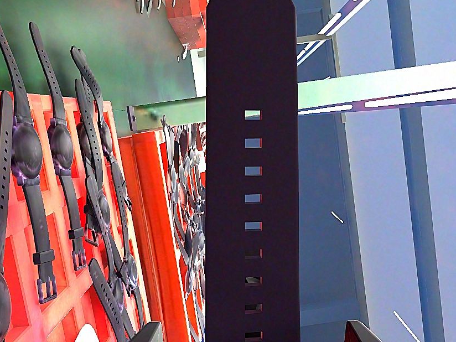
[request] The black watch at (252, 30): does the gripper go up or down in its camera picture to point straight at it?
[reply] Up
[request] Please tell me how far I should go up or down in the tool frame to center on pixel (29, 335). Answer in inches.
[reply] Down 5.8 inches
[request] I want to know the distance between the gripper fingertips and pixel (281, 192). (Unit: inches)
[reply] 1.4 inches
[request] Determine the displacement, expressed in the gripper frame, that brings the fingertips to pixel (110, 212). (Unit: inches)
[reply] Left 6.3 inches, then down 7.0 inches, then forward 14.8 inches
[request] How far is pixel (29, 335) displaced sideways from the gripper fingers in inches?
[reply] Left 5.8 inches
